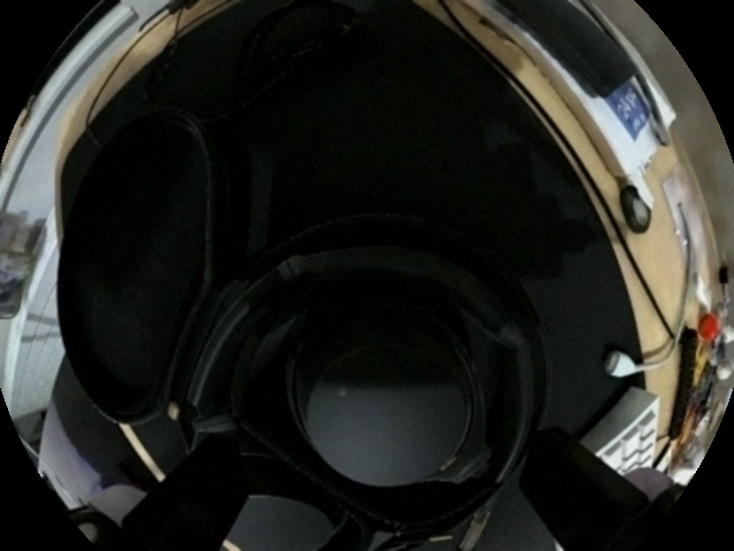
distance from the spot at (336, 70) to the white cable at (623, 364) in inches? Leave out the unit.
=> 11.5
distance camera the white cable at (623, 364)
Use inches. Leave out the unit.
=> 4.8
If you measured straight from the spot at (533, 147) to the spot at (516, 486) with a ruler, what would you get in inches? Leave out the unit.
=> 9.6
